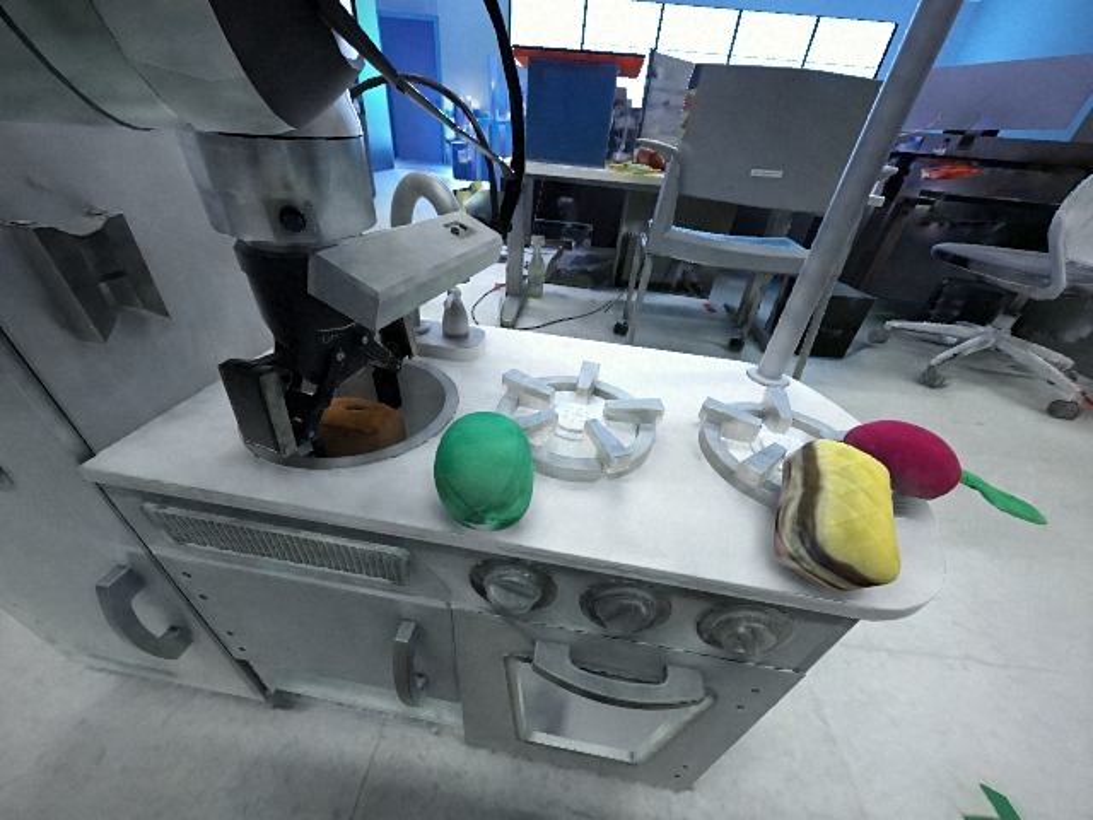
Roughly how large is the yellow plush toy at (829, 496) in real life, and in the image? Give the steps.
Physical size: about 8.5 cm
Edges: (822, 439), (842, 591)
Size in pixels = sqrt((842 - 822)^2 + (591 - 439)^2) = 153 px
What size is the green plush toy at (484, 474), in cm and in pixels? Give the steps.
Physical size: about 7.0 cm
Edges: (484, 412), (484, 531)
Size in pixels = 531 - 412 = 119 px
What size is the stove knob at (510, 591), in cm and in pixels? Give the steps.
Physical size: about 3.5 cm
Edges: (487, 591), (541, 591)
Size in pixels = 541 - 487 = 54 px
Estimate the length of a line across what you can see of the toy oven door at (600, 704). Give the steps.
Physical size: about 25.1 cm
Edges: (459, 678), (746, 732)
Size in pixels = sqrt((746 - 459)^2 + (732 - 678)^2) = 292 px
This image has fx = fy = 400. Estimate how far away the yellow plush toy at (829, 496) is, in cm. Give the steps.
Distance = focal length * physical size / size in pixels = 400 * 8.5 / 153 = 22.2 cm
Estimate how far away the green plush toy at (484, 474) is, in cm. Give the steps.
Distance = focal length * physical size / size in pixels = 400 * 7.0 / 119 = 23.5 cm
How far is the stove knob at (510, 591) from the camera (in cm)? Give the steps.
Distance = focal length * physical size / size in pixels = 400 * 3.5 / 54 = 25.9 cm
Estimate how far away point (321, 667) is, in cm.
39.0
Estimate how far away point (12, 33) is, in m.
0.10
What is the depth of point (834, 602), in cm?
22.1
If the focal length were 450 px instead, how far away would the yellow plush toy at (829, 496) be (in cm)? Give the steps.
Distance = focal length * physical size / size in pixels = 450 * 8.5 / 153 = 25.0 cm
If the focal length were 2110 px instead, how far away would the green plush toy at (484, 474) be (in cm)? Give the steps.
Distance = focal length * physical size / size in pixels = 2110 * 7.0 / 119 = 124.1 cm
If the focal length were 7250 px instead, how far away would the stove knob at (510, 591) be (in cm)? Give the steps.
Distance = focal length * physical size / size in pixels = 7250 * 3.5 / 54 = 469.9 cm
